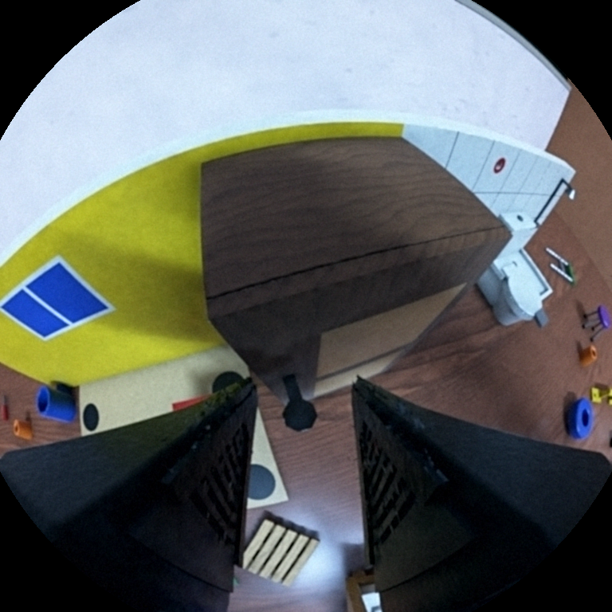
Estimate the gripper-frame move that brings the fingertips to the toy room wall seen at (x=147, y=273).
left 95 mm, up 38 mm, forward 53 mm
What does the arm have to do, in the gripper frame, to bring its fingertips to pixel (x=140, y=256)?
left 91 mm, up 49 mm, forward 44 mm
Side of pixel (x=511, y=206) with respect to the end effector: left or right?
right
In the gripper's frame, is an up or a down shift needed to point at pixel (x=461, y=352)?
down
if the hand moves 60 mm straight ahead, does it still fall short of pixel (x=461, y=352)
yep
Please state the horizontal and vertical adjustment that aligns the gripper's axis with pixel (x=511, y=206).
right 226 mm, up 107 mm
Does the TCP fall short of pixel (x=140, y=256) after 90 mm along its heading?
nope
